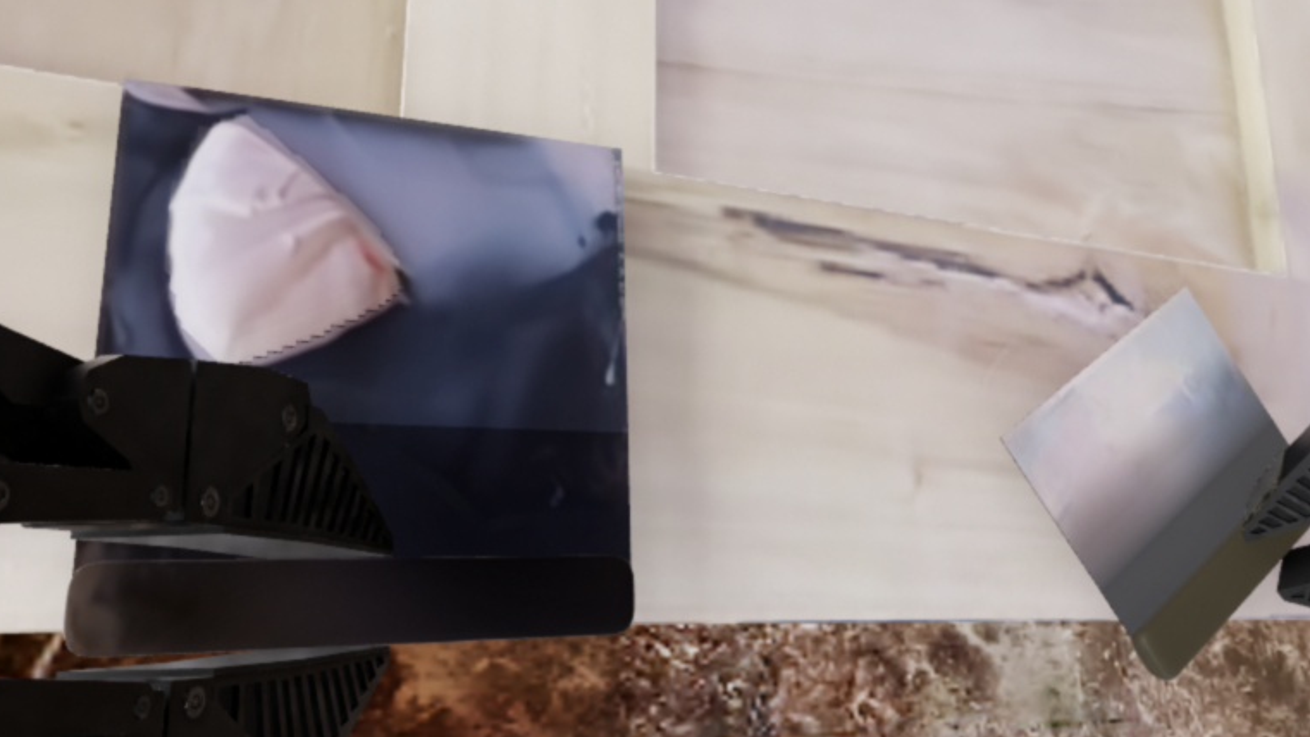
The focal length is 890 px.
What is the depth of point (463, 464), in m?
0.22
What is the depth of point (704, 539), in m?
0.26
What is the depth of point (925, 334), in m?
0.30
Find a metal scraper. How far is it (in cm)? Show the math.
Location: (1112, 477)
Endpoints: (1091, 362), (1244, 599)
Apparent span = sqrt((1244 - 1091)**2 + (599 - 362)**2) = 282 px
Real span ~ 9.5 cm
Distance = focal length * real span / apparent span = 890 * 9.5 / 282 = 30.0 cm
